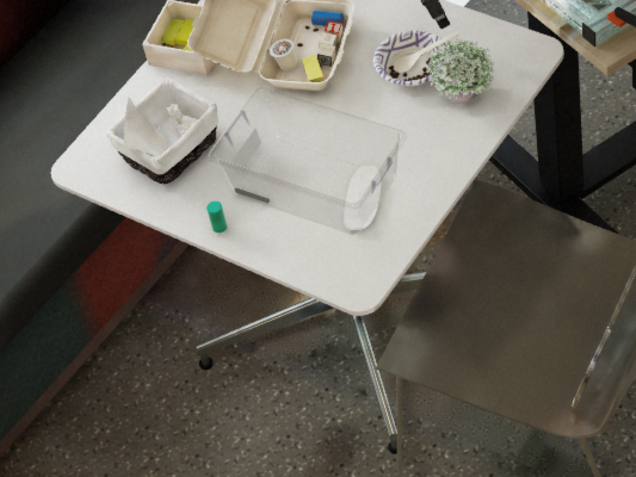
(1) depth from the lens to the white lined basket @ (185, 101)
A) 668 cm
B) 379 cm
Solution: B
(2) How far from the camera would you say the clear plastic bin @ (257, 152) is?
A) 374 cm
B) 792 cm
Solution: A
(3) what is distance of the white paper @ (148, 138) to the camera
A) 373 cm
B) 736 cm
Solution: A
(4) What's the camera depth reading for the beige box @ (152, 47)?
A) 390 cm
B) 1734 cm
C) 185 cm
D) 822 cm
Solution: A
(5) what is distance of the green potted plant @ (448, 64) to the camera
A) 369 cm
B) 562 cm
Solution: A
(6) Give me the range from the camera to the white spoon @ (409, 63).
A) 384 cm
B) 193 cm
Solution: A
